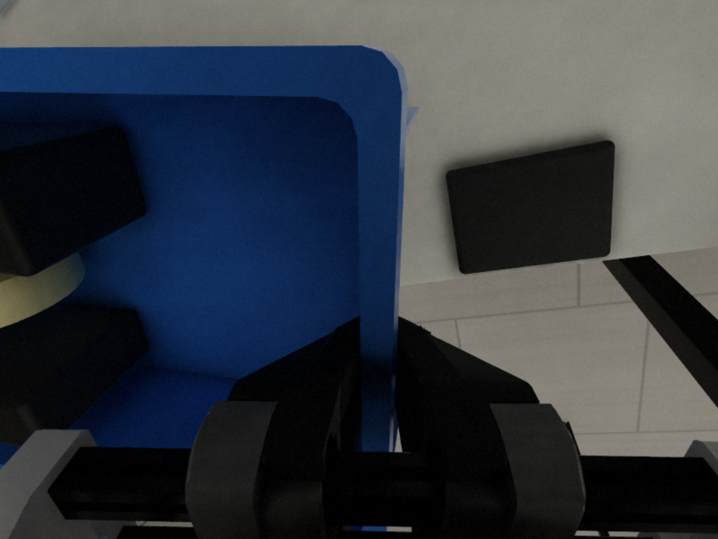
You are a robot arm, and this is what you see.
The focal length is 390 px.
The depth of the black rectangular slab located at 545,210 is 226 mm.
Between the surface at 507,414 and the surface at 123,303, the greater distance from the camera belongs to the surface at 123,303.
From where the picture was taken, the surface at 164,9 is about 220 mm away.
The Euclidean distance from the surface at 164,9 to the black rectangular slab located at 545,210 measures 243 mm.
The difference in camera distance, the surface at 678,69 minus the surface at 381,137, is 110 mm.
Measured from the camera, the surface at 642,132 is 206 mm away.
Along the camera's viewing axis, the surface at 212,397 is 218 mm out.
The surface at 123,303 and the surface at 678,69 sit about 312 mm from each other.
